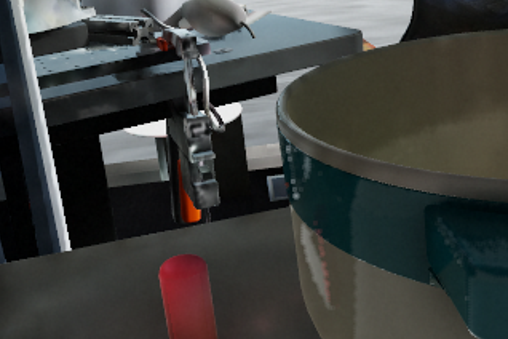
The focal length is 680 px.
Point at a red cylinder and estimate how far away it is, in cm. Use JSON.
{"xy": [194, 311], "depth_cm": 16.3}
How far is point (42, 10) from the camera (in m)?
0.718
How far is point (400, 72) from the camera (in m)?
0.214
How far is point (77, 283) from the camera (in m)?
0.216
